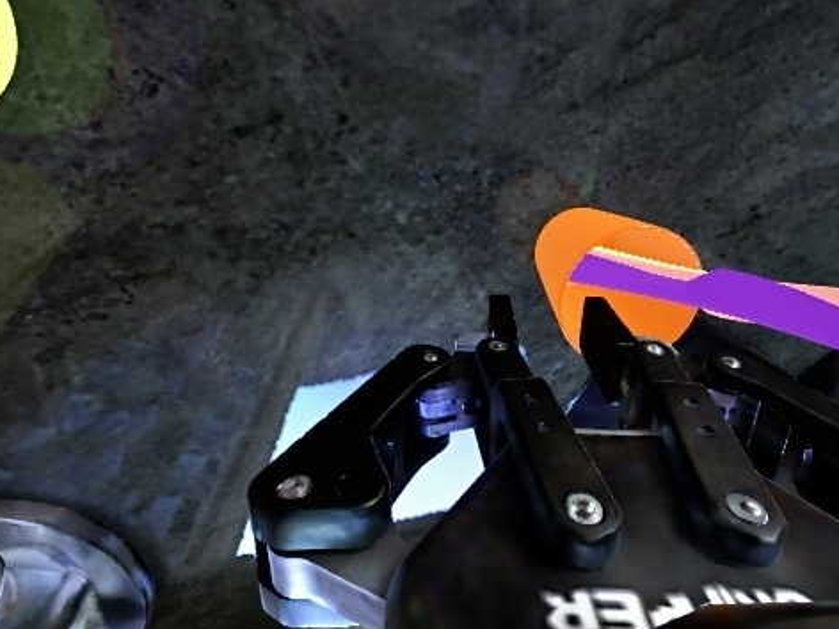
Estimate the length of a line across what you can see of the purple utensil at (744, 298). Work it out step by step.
Physical size: about 2.0 cm
Endpoints: (740, 317), (751, 275)
Size in pixels = sqrt((751 - 740)^2 + (317 - 275)^2) = 43 px
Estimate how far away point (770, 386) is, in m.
0.111
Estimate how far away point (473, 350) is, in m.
0.134
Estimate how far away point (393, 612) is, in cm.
6.4
